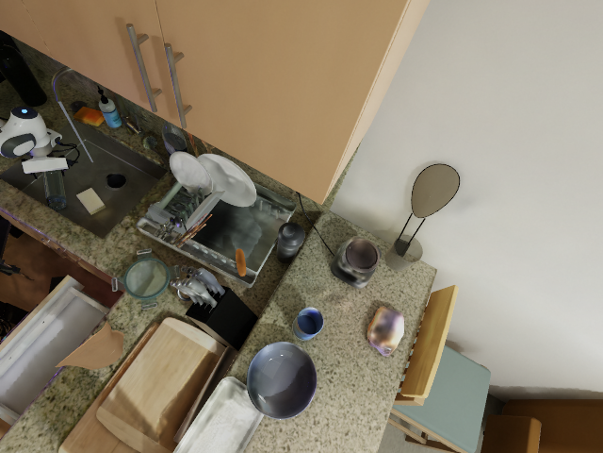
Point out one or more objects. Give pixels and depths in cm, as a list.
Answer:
- bowl (295,378): 104.2 cm
- knife (200,290): 95.1 cm

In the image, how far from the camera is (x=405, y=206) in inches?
44.48

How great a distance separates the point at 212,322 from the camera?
0.995 metres

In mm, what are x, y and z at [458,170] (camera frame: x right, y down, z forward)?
(431, -154, 918)

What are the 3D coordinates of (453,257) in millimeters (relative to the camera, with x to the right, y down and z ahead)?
(555, 112, 1216)

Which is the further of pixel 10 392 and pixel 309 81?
pixel 10 392

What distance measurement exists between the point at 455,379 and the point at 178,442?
3.848 feet

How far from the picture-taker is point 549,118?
2.321 feet

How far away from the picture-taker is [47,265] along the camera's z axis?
199.6 cm

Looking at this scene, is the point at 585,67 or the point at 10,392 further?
the point at 10,392

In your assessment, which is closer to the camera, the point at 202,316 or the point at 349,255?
the point at 202,316

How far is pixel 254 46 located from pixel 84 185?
1.349m

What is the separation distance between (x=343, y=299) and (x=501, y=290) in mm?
591

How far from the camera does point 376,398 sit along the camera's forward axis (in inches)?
41.69

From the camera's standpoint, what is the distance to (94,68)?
2.627ft

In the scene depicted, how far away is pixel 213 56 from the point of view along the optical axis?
1.938 feet

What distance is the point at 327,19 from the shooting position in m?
0.445

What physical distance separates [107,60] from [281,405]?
1012 mm
